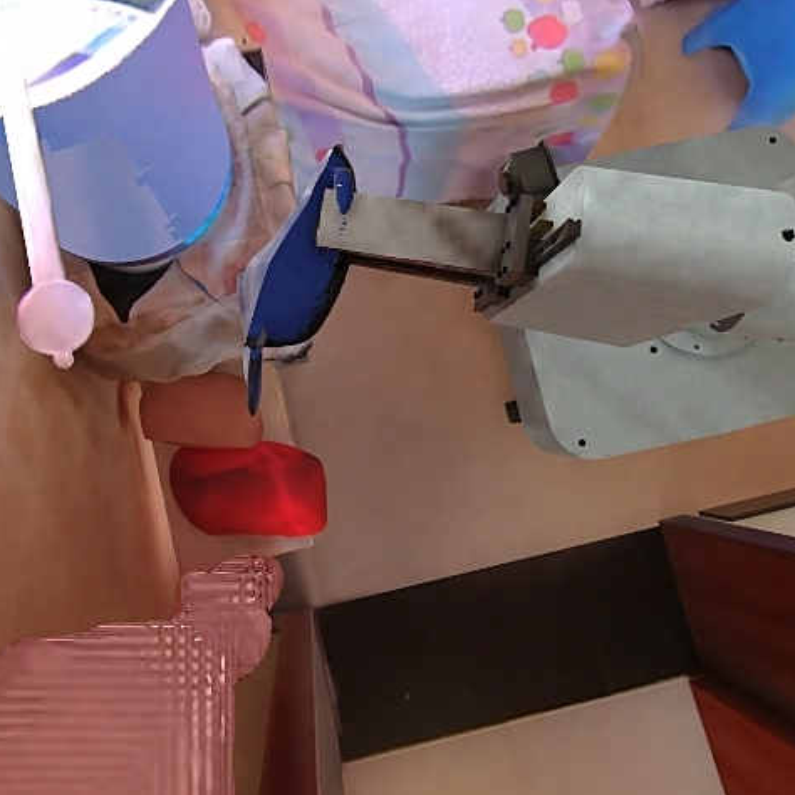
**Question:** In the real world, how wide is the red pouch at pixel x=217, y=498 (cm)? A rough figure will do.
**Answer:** 12

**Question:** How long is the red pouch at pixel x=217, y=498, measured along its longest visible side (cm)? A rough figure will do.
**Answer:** 22

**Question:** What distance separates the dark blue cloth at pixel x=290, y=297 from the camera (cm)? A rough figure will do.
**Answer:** 34

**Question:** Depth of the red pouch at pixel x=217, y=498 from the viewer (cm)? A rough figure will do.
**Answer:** 92

